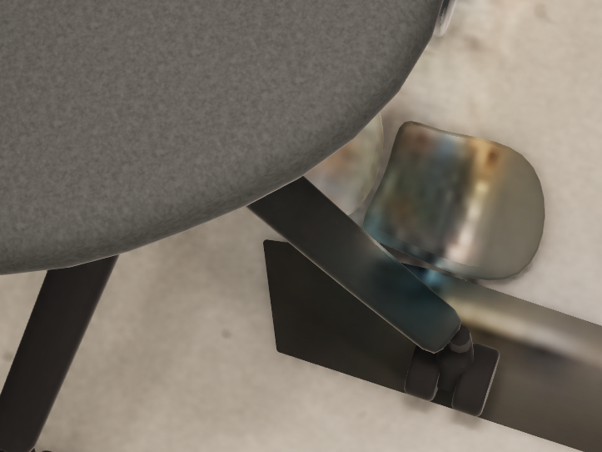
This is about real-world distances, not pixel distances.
Please estimate how far the spot at (338, 155) lies from the spot at (296, 350). A rough figure will do. Use a full sentence.

The distance from the spot at (338, 155) to the spot at (296, 350) is 18 centimeters.

Distance, the spot at (528, 196) to the spot at (534, 234)? A rough figure will do. Use a full sentence.

The direct distance between the spot at (528, 196) and the spot at (534, 234) works out to 3 centimeters.

Give me the range from the camera to the spot at (376, 257). A rough figure will do. Use a full sentence.

Judging by eye, the spot at (376, 257) is 132 centimeters from the camera.

Find the real distance, not the image one, between the spot at (183, 164) and the spot at (64, 268). A rough figure will do. Reply in plain English.

Straight-line distance, the spot at (183, 164) to the spot at (64, 268): 42 centimeters.

distance camera the spot at (338, 155)
A rough figure will do. Use a full sentence.

The spot at (338, 155) sits 145 centimeters from the camera.

the depth at the spot at (296, 350)? A rough figure will do. Use a full sentence.

The spot at (296, 350) appears at a camera distance of 143 centimeters.

